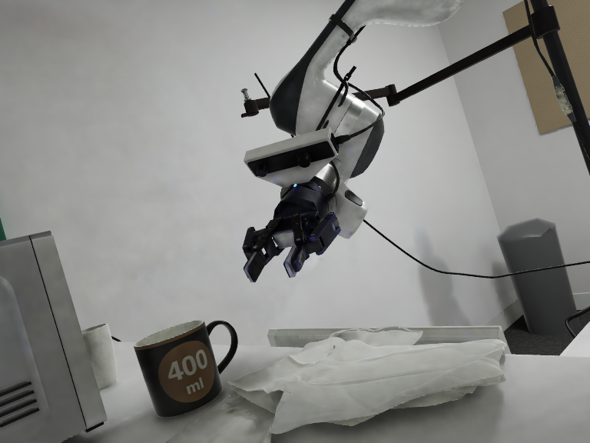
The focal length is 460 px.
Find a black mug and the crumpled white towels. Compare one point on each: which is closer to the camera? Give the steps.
Black mug: at (177, 391), depth: about 54.1 cm
Crumpled white towels: at (412, 378), depth: about 40.5 cm
Compare the depths: 40.5 < 54.1
Answer: crumpled white towels
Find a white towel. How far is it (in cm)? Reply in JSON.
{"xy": [352, 351], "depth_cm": 53.1}
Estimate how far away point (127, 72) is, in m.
1.685
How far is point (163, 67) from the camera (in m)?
1.781
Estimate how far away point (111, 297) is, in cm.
150.0
